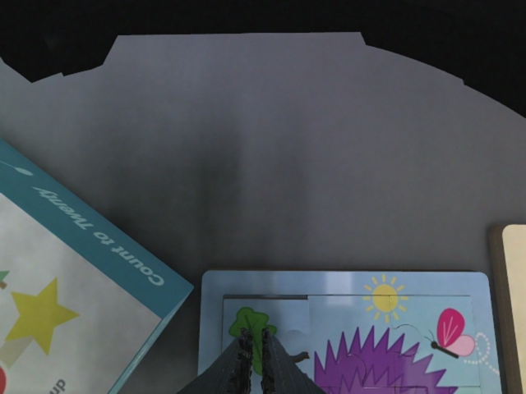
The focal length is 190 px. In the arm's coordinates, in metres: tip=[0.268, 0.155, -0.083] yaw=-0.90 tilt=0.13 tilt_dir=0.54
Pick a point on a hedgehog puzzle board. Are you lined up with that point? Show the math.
Hedgehog puzzle board: at (269, 281)
Spot straight below the gripper: (257, 334)
Gap right in the picture: about 0.006 m
Gap up in the picture: about 0.022 m
Picture right, in the arm's axes = (cos(yaw), sin(yaw)) = (cos(-0.90), sin(-0.90)) = (0.622, -0.783)
Picture up, in the arm's axes = (-sin(yaw), cos(yaw)) = (0.783, 0.622)
Move = gap right * picture right + gap up * picture up = 0.006 * (0.622, -0.783) + 0.022 * (0.783, 0.622) = (0.021, 0.009) m
New position = tip + move = (0.268, 0.155) + (0.021, 0.009) = (0.289, 0.164) m
Length of the move = sqrt(0.021^2 + 0.009^2) = 0.023 m
Lined up (within 0.02 m)? 0.023 >= 0.02, so no
